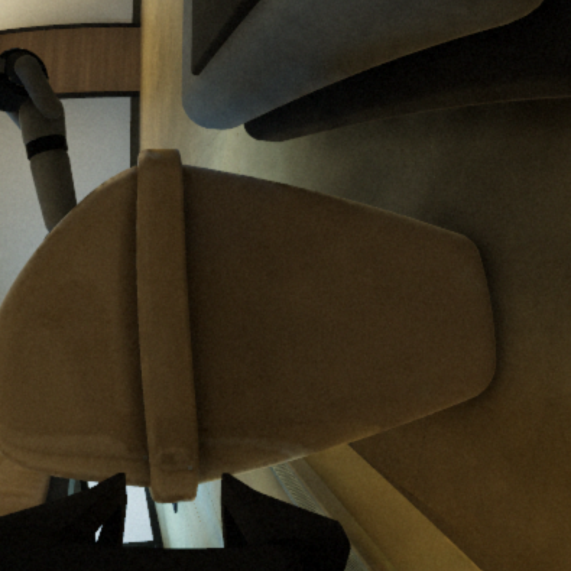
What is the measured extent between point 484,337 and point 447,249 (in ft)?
0.227

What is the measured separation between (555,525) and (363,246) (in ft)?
0.772

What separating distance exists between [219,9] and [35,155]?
394 mm

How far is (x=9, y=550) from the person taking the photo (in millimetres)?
59

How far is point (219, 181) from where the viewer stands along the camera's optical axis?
0.704 feet

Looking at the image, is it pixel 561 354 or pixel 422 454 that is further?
pixel 422 454

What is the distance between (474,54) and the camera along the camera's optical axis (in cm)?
18.3

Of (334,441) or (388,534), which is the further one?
(388,534)

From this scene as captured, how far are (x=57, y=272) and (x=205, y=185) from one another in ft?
0.282

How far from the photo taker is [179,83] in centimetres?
161.5

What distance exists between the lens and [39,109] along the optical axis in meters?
0.492

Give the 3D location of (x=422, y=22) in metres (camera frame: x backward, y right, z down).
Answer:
(-0.150, 0.064, -0.111)

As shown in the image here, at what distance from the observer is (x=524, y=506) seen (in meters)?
0.251

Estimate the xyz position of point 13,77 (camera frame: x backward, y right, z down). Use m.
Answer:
(-0.452, -0.356, -0.311)

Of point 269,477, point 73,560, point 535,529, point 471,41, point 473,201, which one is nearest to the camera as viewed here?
point 73,560

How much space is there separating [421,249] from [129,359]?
19.8 cm

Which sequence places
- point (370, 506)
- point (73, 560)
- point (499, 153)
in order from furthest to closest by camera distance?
point (370, 506)
point (499, 153)
point (73, 560)

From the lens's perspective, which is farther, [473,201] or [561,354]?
[473,201]

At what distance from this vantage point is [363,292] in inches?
9.27

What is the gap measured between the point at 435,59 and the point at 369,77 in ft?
0.223

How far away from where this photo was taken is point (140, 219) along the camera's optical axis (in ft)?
0.589

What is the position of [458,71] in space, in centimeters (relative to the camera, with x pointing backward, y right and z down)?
(-20.2, 10.1, -11.8)

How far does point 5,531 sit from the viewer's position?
0.207 feet
